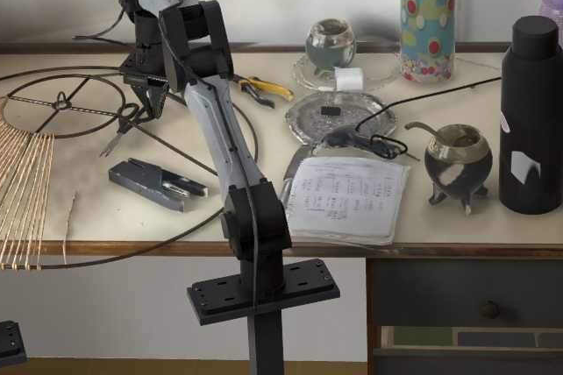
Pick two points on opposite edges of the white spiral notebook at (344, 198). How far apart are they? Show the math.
Actual size ≈ 17.3 cm
Opposite edges: (290, 192), (399, 205)
Apparent size = √((399 − 290)² + (205 − 192)²) = 110 px
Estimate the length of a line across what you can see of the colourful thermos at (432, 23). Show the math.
Actual size ≈ 9.5 cm
Opposite edges: (399, 23), (455, 23)
Apparent size = 455 − 399 = 56 px
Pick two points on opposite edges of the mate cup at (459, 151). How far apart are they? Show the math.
Actual size ≈ 11.6 cm
Opposite edges: (452, 198), (464, 124)
Apparent size = √((464 − 452)² + (198 − 124)²) = 75 px
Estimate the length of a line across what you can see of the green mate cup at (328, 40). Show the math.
Actual size ≈ 9.7 cm
Opposite edges: (322, 19), (338, 69)
Apparent size = √((338 − 322)² + (69 − 19)²) = 52 px
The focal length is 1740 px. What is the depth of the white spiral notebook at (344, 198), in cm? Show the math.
Depth = focal length × actual size ÷ apparent size = 1740 × 17.3 ÷ 110 = 273.7 cm
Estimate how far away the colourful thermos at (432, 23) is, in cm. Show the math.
Depth = focal length × actual size ÷ apparent size = 1740 × 9.5 ÷ 56 = 295.2 cm
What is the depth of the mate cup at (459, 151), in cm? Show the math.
Depth = focal length × actual size ÷ apparent size = 1740 × 11.6 ÷ 75 = 269.1 cm
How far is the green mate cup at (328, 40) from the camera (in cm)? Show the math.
Depth = focal length × actual size ÷ apparent size = 1740 × 9.7 ÷ 52 = 324.6 cm
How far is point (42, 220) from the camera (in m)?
2.644
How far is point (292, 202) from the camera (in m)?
2.703
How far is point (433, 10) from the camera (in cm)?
296.5
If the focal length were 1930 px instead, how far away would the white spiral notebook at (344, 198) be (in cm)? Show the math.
Depth = focal length × actual size ÷ apparent size = 1930 × 17.3 ÷ 110 = 303.5 cm
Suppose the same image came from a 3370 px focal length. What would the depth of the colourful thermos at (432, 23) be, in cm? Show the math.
Depth = focal length × actual size ÷ apparent size = 3370 × 9.5 ÷ 56 = 571.7 cm
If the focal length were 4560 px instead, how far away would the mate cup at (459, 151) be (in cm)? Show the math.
Depth = focal length × actual size ÷ apparent size = 4560 × 11.6 ÷ 75 = 705.3 cm
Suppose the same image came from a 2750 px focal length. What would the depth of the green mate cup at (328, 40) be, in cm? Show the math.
Depth = focal length × actual size ÷ apparent size = 2750 × 9.7 ÷ 52 = 513.0 cm
